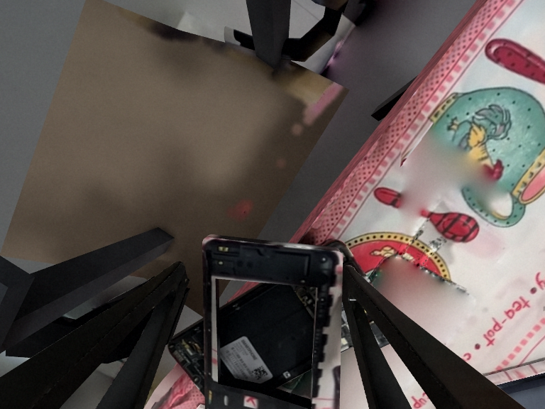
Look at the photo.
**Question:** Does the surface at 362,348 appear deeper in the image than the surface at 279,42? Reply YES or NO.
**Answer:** NO

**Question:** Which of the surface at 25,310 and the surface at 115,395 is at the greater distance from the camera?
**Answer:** The surface at 25,310

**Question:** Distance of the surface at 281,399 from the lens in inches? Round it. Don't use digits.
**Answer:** Four inches

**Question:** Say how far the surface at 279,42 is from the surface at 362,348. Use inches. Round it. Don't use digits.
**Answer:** Fifteen inches

